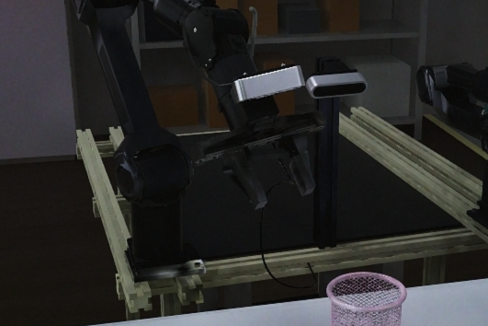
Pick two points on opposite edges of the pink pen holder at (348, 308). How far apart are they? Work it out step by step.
Physical size ≈ 7.8 cm
Edge pixels: (330, 301), (404, 301)
Size in pixels = 404 - 330 = 74 px
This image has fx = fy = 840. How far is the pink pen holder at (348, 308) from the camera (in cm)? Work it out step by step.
Distance = focal length * physical size / size in pixels = 840 * 7.8 / 74 = 88.5 cm
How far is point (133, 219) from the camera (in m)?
1.196
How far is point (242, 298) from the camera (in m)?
1.458
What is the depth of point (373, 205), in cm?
152.6
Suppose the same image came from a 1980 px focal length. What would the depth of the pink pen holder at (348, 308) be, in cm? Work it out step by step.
Distance = focal length * physical size / size in pixels = 1980 * 7.8 / 74 = 208.7 cm
